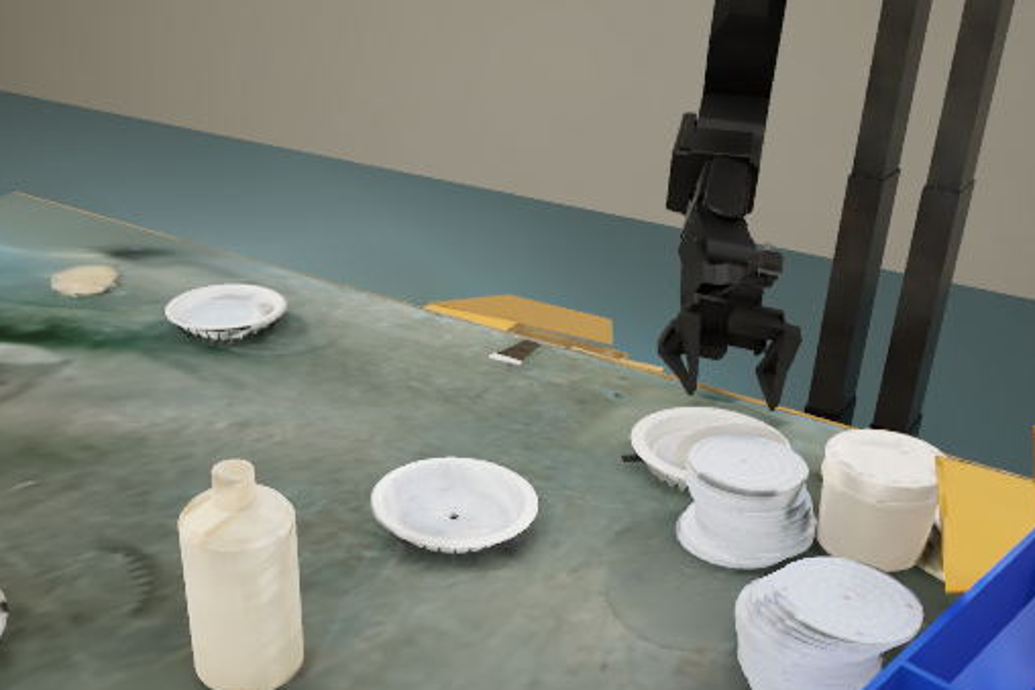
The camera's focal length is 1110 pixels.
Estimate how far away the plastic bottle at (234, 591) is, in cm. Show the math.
True size ~ 8.8 cm
Edges: (187, 596), (299, 586)
Size in the image = sqrt((299 - 187)**2 + (596 - 586)**2) = 112 px
Depth = focal length * true size / size in the image = 1110 * 8.8 / 112 = 87.2 cm
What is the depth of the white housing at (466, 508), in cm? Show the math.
True size ~ 16.3 cm
Edges: (370, 508), (537, 508)
Size in the image = 537 - 370 = 167 px
Depth = focal length * true size / size in the image = 1110 * 16.3 / 167 = 108.3 cm
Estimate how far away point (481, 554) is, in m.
1.069
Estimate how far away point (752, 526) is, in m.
1.030
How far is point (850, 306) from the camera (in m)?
1.539
